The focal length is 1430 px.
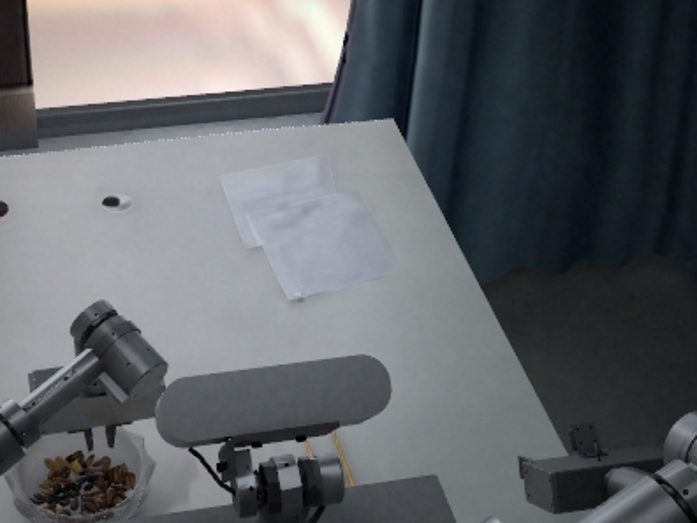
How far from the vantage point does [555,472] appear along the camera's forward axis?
1502 millimetres

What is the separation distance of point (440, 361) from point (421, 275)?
19.0 cm

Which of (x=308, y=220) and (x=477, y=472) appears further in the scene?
(x=308, y=220)

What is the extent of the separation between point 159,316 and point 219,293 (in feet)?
0.332

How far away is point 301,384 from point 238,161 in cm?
145.9

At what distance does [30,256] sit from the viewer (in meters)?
2.144

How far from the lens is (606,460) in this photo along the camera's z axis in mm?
1542

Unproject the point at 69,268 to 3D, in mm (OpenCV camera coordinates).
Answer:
(-418, 11, 2128)

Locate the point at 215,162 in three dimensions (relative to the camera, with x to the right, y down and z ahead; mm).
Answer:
(-220, -164, 2365)

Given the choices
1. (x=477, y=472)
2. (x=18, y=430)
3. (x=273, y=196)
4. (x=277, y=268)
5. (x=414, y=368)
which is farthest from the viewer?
(x=273, y=196)

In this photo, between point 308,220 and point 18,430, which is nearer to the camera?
point 18,430

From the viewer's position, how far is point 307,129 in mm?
2461

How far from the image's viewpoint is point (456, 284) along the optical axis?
7.096 ft

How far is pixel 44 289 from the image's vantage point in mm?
2086

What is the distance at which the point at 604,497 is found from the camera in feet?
4.966

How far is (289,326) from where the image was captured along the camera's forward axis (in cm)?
206.2

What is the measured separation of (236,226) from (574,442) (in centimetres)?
81.1
